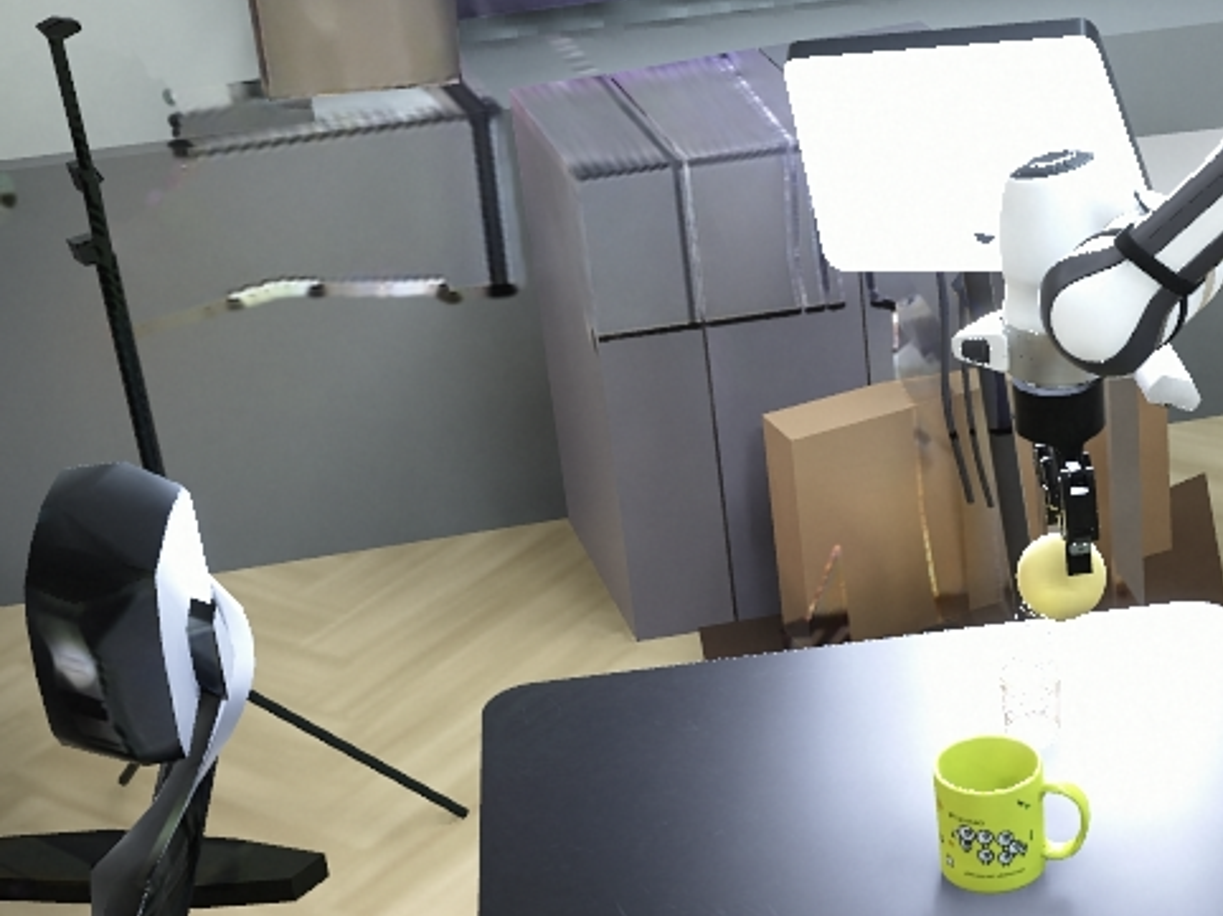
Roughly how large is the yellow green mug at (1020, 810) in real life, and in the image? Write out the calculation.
Actual size ≈ 11.9 cm
Edge pixels: (936, 818), (1088, 804)
Size in pixels = √((1088 − 936)² + (818 − 804)²) = 153 px
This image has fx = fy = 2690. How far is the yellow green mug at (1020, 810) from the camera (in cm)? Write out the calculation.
Depth = focal length × actual size / size in pixels = 2690 × 11.9 / 153 = 209.2 cm
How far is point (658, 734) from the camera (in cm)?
237.1
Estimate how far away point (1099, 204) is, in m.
2.076
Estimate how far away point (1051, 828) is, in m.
2.191
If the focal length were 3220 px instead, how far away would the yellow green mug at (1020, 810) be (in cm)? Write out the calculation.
Depth = focal length × actual size / size in pixels = 3220 × 11.9 / 153 = 250.4 cm
